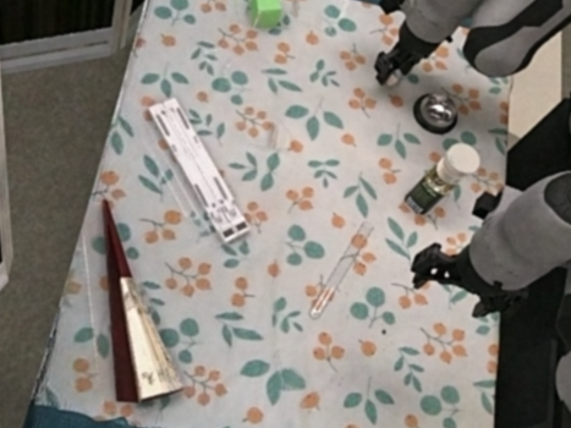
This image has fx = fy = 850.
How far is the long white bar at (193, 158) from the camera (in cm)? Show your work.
Physical span ≈ 27.3 cm
Edges: (161, 102), (237, 235)
Apparent span = sqrt((237 - 161)^2 + (235 - 102)^2) = 153 px
Depth = focal length * physical span / apparent span = 850 * 27.3 / 153 = 151.7 cm
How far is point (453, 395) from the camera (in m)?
1.365
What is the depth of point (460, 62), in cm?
165.2
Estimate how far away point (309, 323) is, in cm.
138.1
